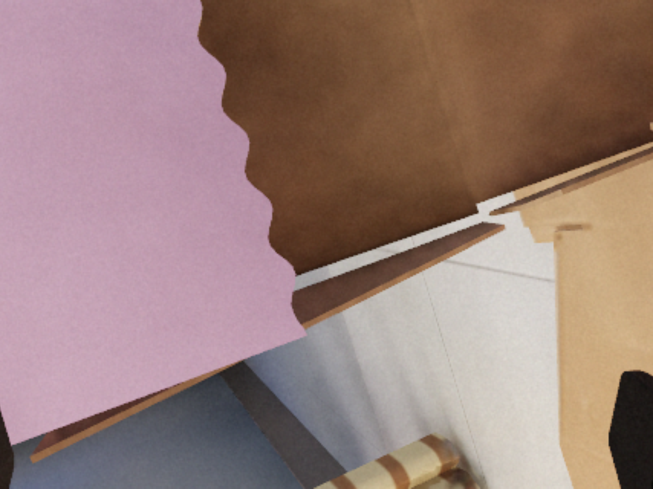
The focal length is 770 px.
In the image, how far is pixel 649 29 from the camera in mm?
296

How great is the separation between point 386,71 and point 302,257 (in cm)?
7.5

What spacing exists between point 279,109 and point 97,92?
123mm

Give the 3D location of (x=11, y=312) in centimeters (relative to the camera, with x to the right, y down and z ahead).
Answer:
(-6.5, 1.4, 16.1)

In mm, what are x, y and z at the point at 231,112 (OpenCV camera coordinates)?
(-34, -48, 281)

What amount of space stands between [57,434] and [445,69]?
0.182 meters

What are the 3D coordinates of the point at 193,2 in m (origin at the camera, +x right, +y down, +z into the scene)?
(-0.029, -0.052, 0.168)

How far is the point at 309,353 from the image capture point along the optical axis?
1.658 metres

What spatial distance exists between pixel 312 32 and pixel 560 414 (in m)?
0.333

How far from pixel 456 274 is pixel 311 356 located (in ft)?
2.951

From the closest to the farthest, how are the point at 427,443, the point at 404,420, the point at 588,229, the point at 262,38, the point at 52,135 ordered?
the point at 52,135, the point at 262,38, the point at 588,229, the point at 427,443, the point at 404,420

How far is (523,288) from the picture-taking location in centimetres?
67.0

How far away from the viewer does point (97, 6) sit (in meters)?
0.164

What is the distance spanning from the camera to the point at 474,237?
0.261 metres

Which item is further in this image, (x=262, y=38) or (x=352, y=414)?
(x=352, y=414)

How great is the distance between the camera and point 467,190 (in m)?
0.289

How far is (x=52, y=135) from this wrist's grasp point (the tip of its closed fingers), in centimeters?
8.7

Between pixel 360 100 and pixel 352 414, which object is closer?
pixel 360 100

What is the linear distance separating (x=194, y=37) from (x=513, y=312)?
1.912 ft

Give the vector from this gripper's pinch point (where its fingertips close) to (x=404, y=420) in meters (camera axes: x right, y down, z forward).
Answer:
(0.119, 0.240, 1.043)

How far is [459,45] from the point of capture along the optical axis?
0.286 meters

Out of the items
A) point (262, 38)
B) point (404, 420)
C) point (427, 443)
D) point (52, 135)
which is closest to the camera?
point (52, 135)

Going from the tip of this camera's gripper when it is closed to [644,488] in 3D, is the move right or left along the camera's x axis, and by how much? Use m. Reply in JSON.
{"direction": "right", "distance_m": 0.045}

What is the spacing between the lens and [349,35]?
28.2 centimetres

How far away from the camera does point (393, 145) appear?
0.286 meters

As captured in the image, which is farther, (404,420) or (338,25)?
(404,420)

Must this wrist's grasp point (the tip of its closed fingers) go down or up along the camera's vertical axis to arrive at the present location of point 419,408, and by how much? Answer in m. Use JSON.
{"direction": "down", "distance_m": 0.202}
